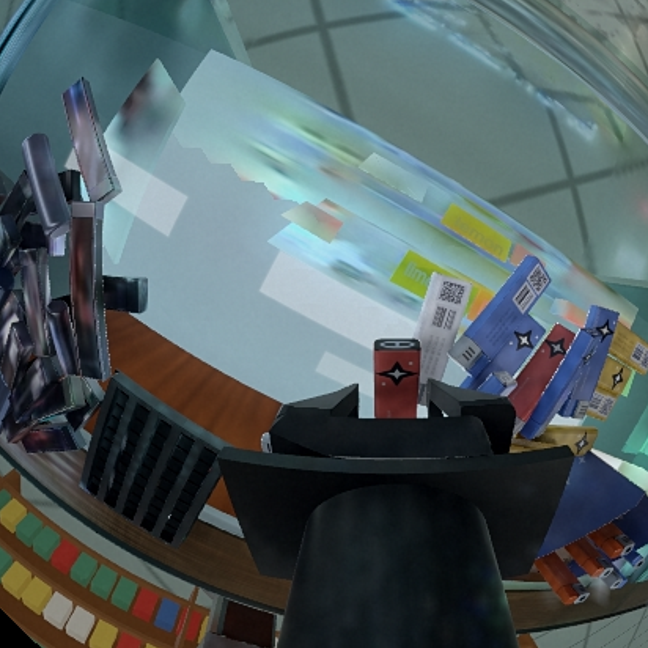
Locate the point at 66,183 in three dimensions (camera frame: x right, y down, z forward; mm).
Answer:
(-178, -81, 190)

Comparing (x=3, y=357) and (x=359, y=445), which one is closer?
(x=359, y=445)

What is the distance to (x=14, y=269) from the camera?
0.645 ft

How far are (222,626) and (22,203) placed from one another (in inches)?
31.54

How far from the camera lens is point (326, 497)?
0.098 m

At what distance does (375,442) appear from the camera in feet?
0.361

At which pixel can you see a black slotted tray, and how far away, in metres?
(143, 480), 0.245 metres

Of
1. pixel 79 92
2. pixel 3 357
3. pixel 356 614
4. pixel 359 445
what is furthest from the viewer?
pixel 3 357

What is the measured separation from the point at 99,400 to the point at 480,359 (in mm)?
251

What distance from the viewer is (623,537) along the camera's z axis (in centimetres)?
18.1

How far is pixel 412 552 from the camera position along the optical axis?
0.070 m

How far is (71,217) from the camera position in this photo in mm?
184

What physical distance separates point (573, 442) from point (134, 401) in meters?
0.313

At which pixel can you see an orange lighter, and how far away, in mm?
(555, 568), 216 mm

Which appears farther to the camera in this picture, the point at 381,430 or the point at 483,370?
the point at 483,370

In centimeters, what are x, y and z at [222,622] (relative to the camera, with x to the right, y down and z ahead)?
(-24.2, 63.6, 57.8)

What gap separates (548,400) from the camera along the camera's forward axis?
0.195 metres

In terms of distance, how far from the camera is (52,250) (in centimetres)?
20.0
